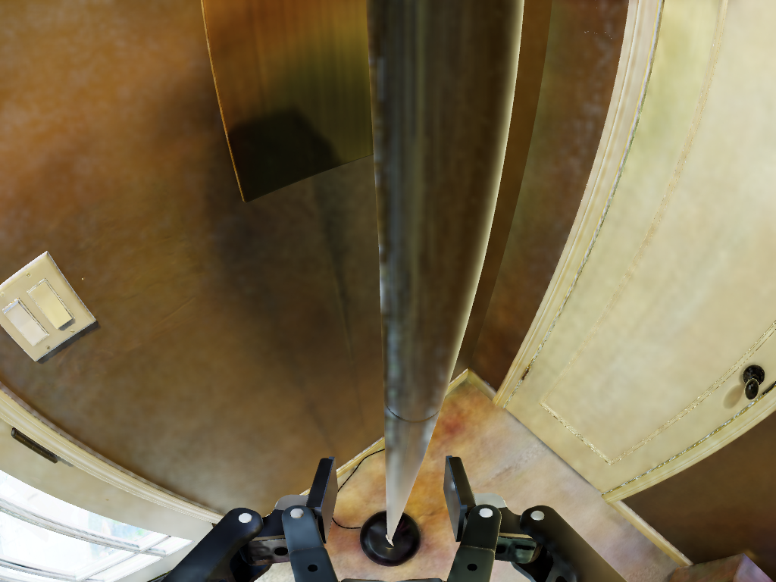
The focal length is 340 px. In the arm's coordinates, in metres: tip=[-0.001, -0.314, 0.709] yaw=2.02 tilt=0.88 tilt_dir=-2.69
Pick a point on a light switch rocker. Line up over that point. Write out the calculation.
Light switch rocker: pixel (47, 300)
Going straight down, the gripper lands at: (391, 535)
Error right in the image ≈ -0.387 m
Error up in the image ≈ 0.125 m
Image right, in the arm's axes = (cos(yaw), sin(yaw)) = (cos(2.02), sin(2.02)) = (-0.434, 0.901)
Image up, in the arm's axes = (-sin(yaw), cos(yaw)) = (-0.901, -0.434)
Move = error right × image right + error up × image up = -0.387 × (-0.434, 0.901) + 0.125 × (-0.901, -0.434) = (0.055, -0.403) m
New position = tip + move = (-0.001, -0.314) + (0.055, -0.403) = (0.054, -0.717) m
Distance to move = √(0.055² + (-0.403)²) = 0.407 m
Lined up already (within 0.02 m)? 0.407 ≥ 0.02, so no
